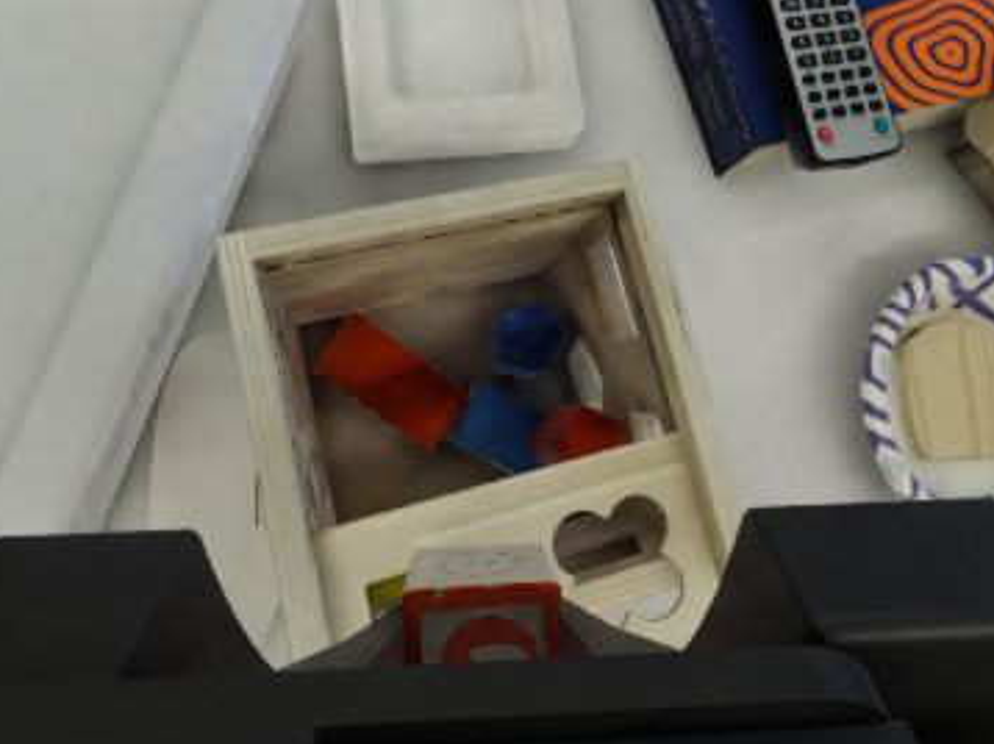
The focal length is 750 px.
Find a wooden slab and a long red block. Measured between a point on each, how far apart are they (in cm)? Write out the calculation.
Wooden slab: pixel (942, 370), depth ≈ 40.3 cm
Long red block: pixel (426, 420), depth ≈ 31.9 cm
Difference in the image plane ≈ 26.9 cm
Depth difference = 40.3 - 31.9 = 8.4 cm
Straight-line distance = √(difference in the image plane² + depth difference²) = √(26.9² + 8.4²) = 28.2 cm
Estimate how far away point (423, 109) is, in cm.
36.1
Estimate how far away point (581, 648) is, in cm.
11.2
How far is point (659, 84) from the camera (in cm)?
41.8
